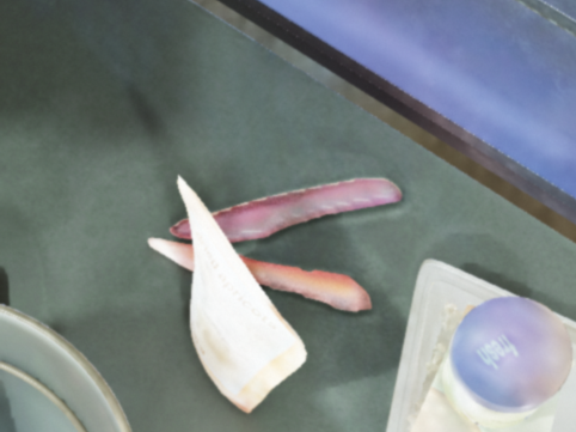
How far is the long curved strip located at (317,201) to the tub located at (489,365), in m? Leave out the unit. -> 0.25
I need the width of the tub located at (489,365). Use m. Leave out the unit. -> 0.09
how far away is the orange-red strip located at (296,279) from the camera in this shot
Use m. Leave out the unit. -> 1.67
